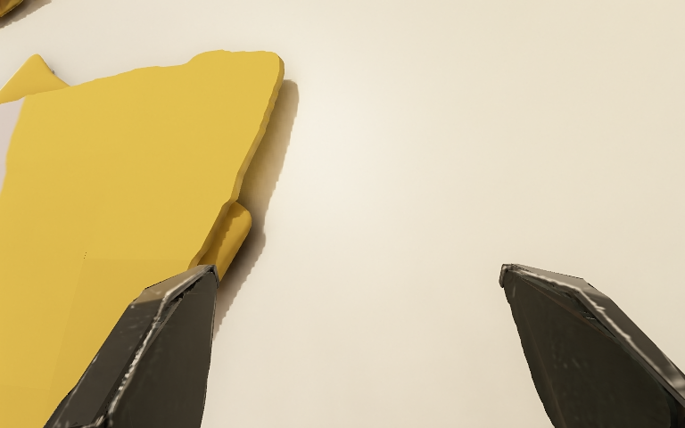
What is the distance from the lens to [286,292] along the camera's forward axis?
20.1cm

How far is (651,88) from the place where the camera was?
0.19 m

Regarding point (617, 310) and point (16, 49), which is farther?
point (16, 49)

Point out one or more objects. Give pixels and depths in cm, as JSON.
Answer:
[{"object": "flat yellow cloth", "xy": [239, 222], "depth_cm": 20.6}]

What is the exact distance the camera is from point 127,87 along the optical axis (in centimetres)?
25.0

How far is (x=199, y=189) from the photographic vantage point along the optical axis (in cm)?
20.9

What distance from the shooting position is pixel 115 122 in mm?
241

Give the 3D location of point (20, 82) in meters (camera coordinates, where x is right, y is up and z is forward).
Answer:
(-0.202, 0.083, 0.289)

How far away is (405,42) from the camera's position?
0.756 feet

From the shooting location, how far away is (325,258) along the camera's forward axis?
0.659 ft

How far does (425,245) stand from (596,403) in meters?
0.12

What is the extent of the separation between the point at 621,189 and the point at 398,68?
11.2 cm

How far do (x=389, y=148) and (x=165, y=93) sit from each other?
122 millimetres

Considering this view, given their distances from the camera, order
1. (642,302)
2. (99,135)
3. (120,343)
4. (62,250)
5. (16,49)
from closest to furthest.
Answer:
(120,343) → (642,302) → (62,250) → (99,135) → (16,49)

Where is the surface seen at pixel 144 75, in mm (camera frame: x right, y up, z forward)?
(-108, 75, 251)

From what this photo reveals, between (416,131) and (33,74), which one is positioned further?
(33,74)

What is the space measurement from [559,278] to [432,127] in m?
0.13

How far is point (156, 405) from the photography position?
0.221 ft
